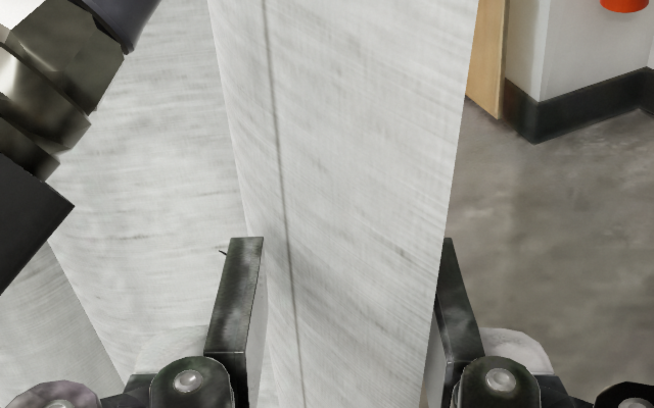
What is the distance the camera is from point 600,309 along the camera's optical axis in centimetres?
164.4

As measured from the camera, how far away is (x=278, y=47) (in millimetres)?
105

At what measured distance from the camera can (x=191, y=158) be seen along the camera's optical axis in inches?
8.73

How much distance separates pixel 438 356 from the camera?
0.391 feet

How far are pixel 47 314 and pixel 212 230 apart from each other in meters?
0.169

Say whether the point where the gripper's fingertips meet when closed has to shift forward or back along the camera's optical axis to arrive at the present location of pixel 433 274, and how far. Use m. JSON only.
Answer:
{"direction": "back", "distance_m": 0.041}

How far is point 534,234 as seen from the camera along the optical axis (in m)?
1.861

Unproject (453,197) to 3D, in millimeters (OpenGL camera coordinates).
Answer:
(369, 19, -2014)

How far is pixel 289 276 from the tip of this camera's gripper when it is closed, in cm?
1.1

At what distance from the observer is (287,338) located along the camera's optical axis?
176mm

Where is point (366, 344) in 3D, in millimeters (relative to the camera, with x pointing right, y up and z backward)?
(8, -29, -141)

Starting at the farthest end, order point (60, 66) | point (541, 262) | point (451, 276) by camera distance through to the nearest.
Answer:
point (541, 262) → point (451, 276) → point (60, 66)

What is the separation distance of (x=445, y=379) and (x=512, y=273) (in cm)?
171.6

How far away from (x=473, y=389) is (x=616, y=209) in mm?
1954

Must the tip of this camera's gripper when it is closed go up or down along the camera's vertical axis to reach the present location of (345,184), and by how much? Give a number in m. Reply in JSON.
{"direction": "up", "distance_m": 0.018}

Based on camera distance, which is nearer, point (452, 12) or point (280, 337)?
point (452, 12)

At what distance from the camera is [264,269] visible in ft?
0.470

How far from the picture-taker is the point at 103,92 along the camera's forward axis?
0.066 meters

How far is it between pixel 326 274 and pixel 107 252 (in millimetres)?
141

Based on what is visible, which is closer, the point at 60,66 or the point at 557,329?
the point at 60,66

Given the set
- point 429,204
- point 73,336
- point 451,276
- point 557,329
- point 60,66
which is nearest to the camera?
point 60,66

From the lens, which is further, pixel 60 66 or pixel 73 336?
pixel 73 336

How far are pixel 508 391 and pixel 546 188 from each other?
6.537 ft

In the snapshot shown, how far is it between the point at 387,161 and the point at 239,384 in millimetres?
47

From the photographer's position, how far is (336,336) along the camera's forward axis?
150mm

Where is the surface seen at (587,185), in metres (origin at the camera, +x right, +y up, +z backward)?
(0.751, 0.055, -1.987)

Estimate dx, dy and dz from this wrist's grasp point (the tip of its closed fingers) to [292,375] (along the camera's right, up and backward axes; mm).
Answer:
(-12, -33, -41)
